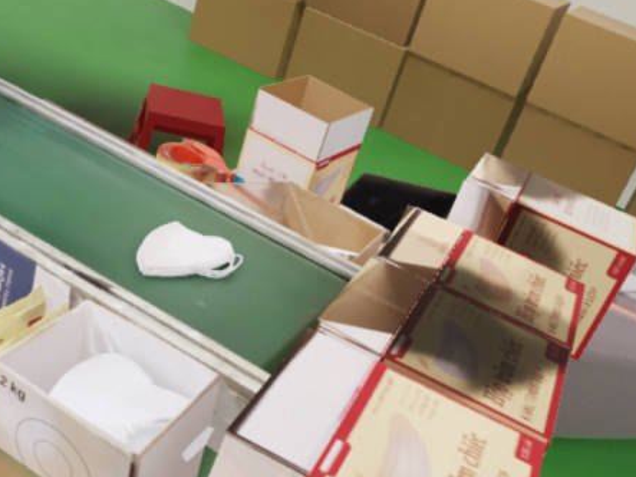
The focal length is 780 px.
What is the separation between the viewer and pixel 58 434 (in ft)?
2.684

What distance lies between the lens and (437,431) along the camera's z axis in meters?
0.787

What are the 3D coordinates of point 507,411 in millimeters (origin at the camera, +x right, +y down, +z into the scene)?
(207, 189, 847)

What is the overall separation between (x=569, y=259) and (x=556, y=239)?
0.038m

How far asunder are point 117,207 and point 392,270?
0.432 meters

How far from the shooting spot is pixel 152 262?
1.042 m

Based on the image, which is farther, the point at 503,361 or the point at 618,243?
the point at 618,243

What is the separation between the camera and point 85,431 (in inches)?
31.45

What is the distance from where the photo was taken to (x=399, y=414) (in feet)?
2.606

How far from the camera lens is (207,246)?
1.113 m

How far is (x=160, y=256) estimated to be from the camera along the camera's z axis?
105.5 centimetres

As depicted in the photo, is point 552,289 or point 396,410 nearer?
point 396,410

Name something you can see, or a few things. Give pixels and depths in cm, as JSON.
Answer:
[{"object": "box", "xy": [513, 387], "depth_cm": 89.0}]

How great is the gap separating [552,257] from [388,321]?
0.416 metres

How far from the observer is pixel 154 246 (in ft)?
3.519

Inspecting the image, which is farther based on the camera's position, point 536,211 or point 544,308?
point 536,211

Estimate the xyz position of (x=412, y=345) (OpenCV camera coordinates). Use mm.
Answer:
(110, 124, 903)

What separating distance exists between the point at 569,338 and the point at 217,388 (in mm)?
465
